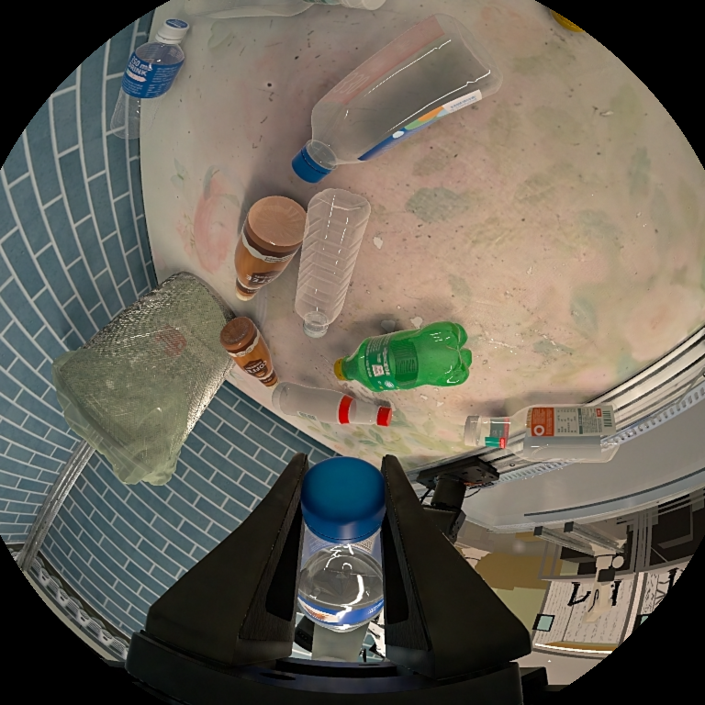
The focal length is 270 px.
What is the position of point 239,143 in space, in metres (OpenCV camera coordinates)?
(-0.115, -0.212, 0.204)

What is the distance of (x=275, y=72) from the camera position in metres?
0.139

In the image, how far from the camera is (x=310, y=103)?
0.515ft

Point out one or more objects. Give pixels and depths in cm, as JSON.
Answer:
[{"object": "brown plastic bottle", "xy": [262, 262], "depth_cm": 22.7}, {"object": "grey bin", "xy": [216, 297], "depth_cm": 39.8}, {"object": "green plastic bottle", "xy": [436, 362], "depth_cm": 22.9}, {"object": "clear plastic bottle", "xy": [568, 436], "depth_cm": 22.3}]

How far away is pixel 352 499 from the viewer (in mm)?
76

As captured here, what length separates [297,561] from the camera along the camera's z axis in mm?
72

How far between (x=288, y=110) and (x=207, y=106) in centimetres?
11.0

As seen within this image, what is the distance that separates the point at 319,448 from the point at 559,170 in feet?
2.526

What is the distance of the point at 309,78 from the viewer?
139 mm

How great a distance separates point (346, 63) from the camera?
12.3 centimetres

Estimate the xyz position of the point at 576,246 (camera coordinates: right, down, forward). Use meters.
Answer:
(0.176, -0.083, 0.152)

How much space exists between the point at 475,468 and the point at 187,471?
66.1cm

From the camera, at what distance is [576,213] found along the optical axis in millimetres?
136

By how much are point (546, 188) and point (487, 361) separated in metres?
0.188

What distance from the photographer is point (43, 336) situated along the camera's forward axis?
10.02 inches

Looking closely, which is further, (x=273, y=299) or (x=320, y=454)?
(x=320, y=454)

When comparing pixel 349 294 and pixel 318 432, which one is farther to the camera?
pixel 318 432

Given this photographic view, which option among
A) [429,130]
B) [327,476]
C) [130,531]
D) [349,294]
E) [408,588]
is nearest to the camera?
[408,588]
